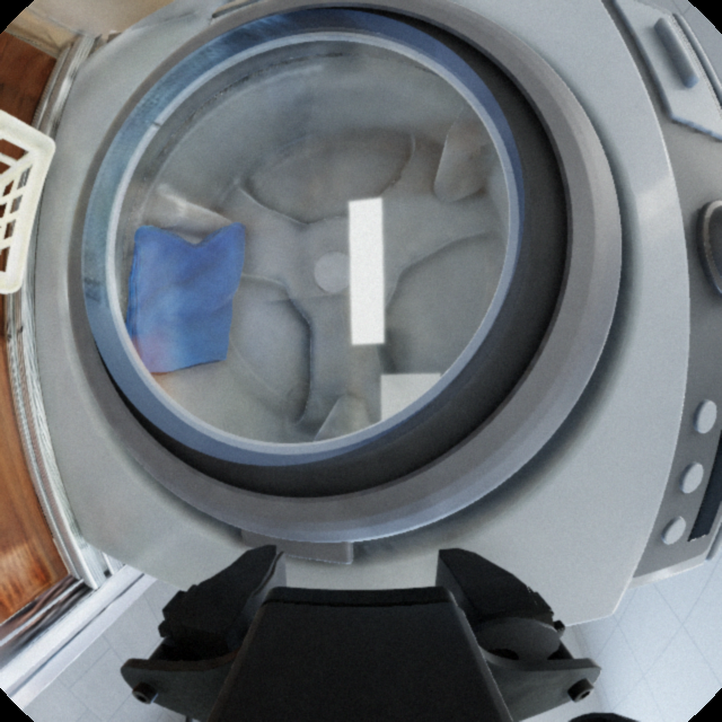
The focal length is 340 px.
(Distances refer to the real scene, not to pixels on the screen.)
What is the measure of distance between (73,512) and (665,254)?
35.4 centimetres

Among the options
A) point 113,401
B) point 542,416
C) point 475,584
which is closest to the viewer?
point 475,584

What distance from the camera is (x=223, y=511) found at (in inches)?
4.59

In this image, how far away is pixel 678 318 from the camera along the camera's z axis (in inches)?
3.34

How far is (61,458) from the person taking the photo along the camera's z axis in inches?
5.94

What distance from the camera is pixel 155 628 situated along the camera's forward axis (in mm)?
999

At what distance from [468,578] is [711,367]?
146mm

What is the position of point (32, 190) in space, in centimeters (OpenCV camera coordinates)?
(-19.6, -10.2, 11.2)

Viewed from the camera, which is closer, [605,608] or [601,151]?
[601,151]

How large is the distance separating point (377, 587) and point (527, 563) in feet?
0.207

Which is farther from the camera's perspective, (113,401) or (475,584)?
(113,401)

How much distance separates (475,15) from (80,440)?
0.922 feet

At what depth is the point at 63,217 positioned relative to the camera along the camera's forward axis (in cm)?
12.7

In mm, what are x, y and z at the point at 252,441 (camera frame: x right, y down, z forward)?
(-41, 30, 119)

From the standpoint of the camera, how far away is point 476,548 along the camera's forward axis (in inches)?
4.31

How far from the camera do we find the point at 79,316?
0.121 meters

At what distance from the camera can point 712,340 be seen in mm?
93
